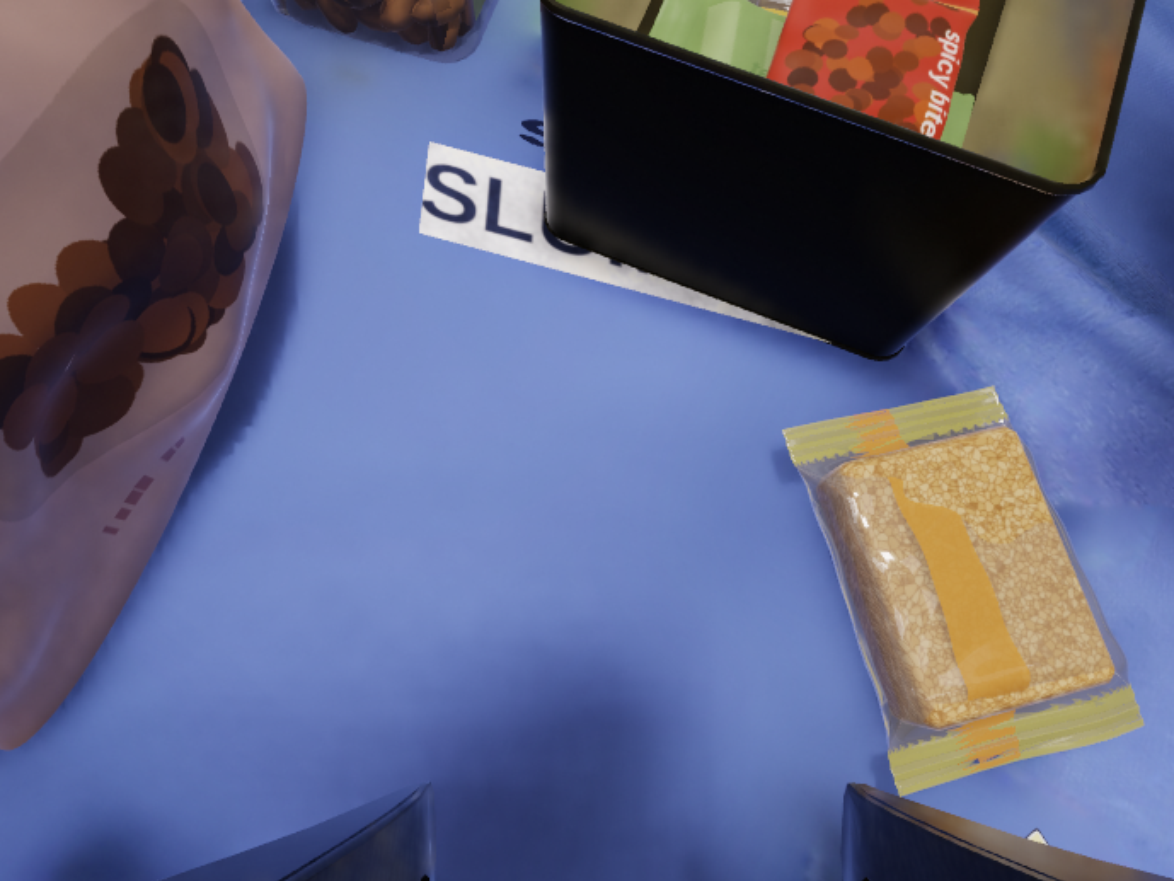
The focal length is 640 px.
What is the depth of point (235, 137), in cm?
15.4
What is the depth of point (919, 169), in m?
0.138
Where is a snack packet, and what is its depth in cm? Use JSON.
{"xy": [948, 658], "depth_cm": 16.1}
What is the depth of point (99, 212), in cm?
11.7
